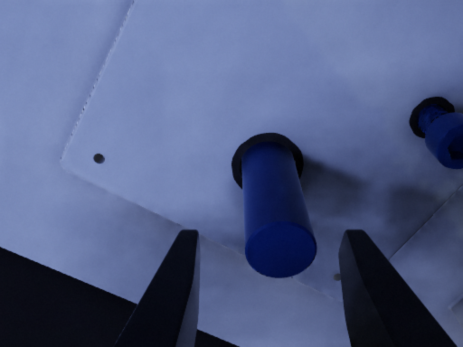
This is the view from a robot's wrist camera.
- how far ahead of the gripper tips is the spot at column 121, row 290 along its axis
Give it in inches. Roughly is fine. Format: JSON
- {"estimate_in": 1}
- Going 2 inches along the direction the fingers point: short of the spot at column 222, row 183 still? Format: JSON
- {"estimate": false}
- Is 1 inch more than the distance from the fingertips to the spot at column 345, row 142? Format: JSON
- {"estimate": false}
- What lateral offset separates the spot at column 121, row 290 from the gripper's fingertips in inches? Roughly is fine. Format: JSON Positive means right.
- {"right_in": -2}
